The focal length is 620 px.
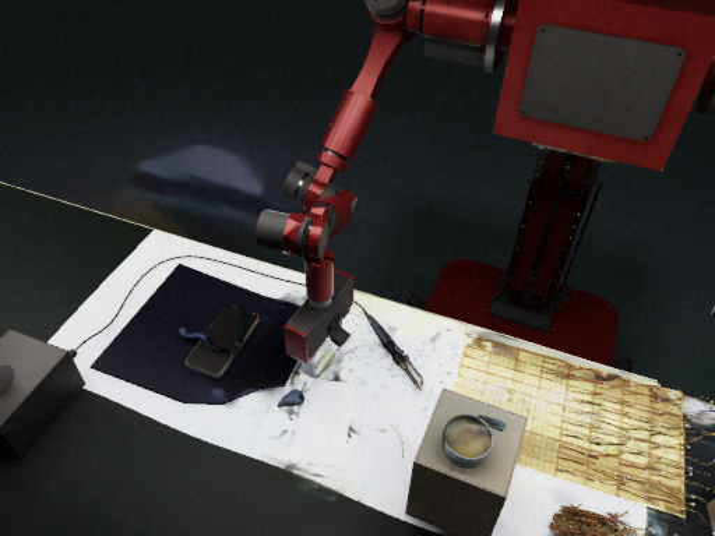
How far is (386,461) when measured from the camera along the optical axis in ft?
3.48

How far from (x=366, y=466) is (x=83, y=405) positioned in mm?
529

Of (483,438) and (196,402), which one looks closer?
(483,438)

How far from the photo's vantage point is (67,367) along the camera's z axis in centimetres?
110.0

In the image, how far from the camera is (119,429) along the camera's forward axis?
109.7 centimetres

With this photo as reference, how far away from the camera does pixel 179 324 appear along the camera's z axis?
4.128 ft

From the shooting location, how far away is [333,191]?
4.058 feet

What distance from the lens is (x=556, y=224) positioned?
159.9 cm

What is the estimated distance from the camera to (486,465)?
0.87 metres

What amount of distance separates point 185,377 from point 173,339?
98 millimetres

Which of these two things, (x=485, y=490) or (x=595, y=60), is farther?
(x=595, y=60)

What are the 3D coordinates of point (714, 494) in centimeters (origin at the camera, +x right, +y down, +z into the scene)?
(59.1, 37.6, 102.5)

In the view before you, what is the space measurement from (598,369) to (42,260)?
1.21m

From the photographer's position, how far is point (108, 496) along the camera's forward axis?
1011mm

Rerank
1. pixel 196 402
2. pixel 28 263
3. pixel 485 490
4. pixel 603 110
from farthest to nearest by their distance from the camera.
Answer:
pixel 28 263 > pixel 196 402 > pixel 603 110 > pixel 485 490

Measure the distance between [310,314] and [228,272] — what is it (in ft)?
1.30

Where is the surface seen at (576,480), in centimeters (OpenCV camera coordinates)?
(36.6, 35.7, 103.6)

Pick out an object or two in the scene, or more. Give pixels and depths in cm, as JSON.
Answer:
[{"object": "yellow grid board", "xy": [578, 436], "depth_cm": 109.7}, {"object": "large box", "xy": [437, 500], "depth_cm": 91.9}, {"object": "round tin", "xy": [468, 441], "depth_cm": 87.6}, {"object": "dark flat sheet", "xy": [151, 345], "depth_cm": 122.0}]
